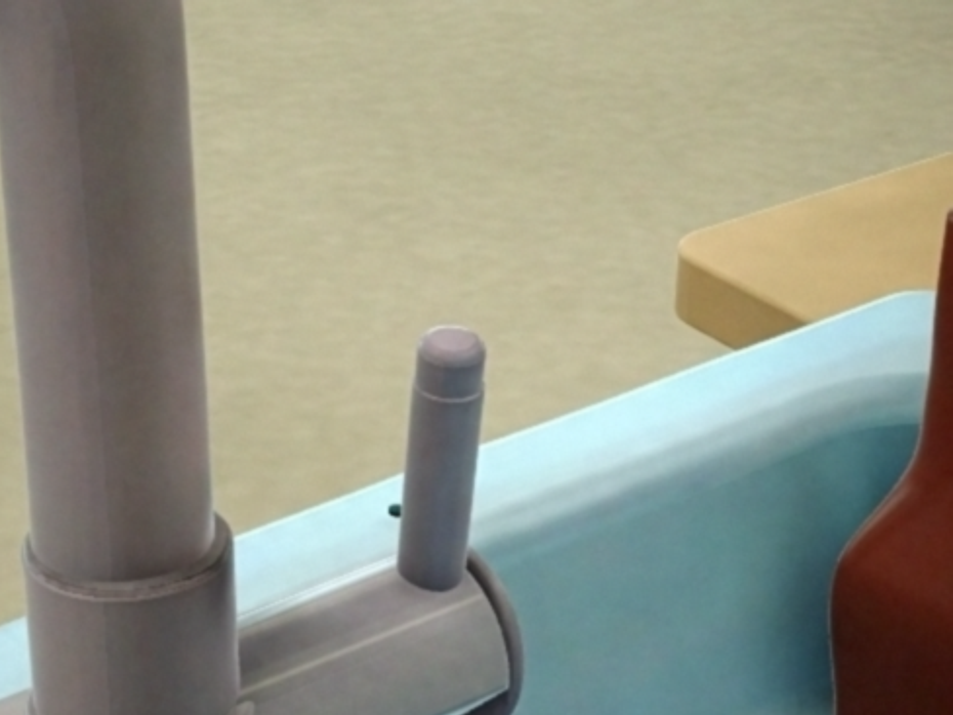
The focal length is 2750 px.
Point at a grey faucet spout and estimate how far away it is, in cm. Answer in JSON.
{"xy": [100, 153], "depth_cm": 27.6}
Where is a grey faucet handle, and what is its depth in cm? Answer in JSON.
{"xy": [434, 522], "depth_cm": 32.4}
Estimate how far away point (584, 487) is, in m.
0.460
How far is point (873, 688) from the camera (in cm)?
45.7
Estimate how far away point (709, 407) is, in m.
0.484
